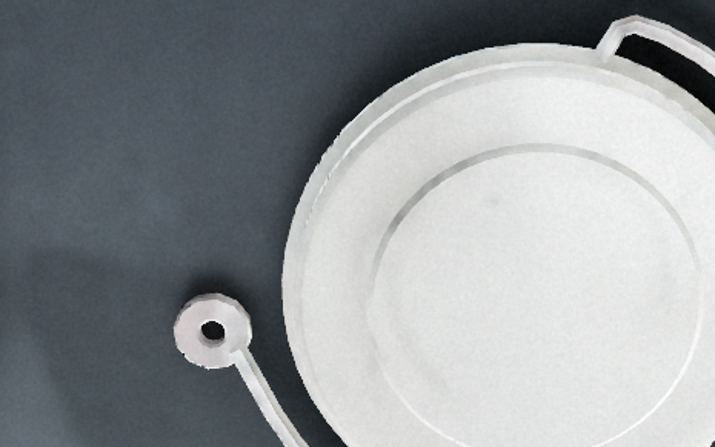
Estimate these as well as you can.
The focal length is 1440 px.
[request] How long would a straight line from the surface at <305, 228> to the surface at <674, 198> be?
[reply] ~27mm
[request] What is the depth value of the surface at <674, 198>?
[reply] ~103mm
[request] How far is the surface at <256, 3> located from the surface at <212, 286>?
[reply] ~22mm
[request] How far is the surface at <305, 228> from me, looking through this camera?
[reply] ~105mm
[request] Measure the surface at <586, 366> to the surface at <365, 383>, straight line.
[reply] ~17mm
